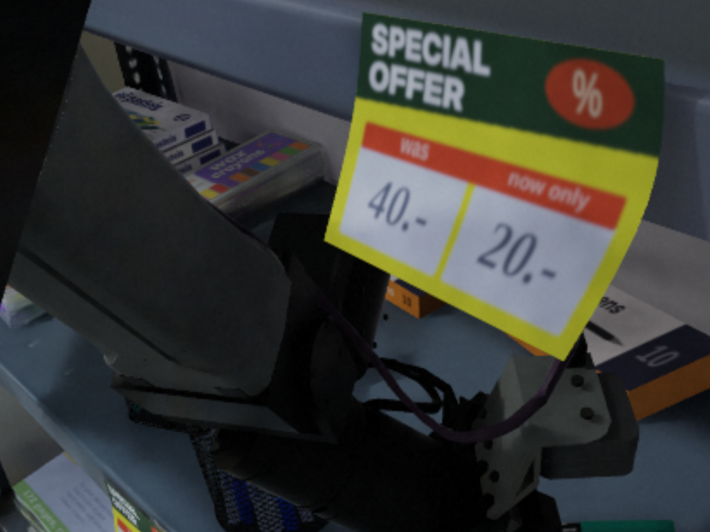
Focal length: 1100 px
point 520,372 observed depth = 50.1 cm
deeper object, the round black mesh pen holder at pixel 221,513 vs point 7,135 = the round black mesh pen holder at pixel 221,513
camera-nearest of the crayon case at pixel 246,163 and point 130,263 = point 130,263
